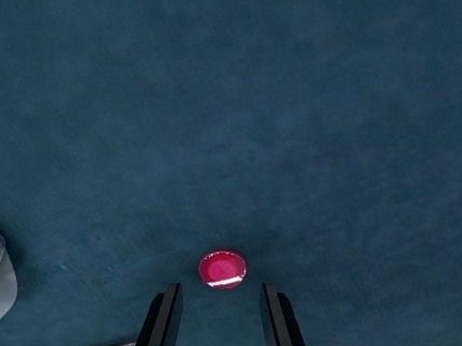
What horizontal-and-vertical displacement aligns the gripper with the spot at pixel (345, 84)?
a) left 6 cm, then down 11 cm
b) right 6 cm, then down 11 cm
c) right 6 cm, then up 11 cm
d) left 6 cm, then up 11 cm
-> c
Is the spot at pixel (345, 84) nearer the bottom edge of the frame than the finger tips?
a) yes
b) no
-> b
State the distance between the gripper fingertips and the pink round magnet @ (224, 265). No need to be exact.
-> 2 cm
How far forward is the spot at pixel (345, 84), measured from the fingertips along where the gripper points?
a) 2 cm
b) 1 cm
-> a
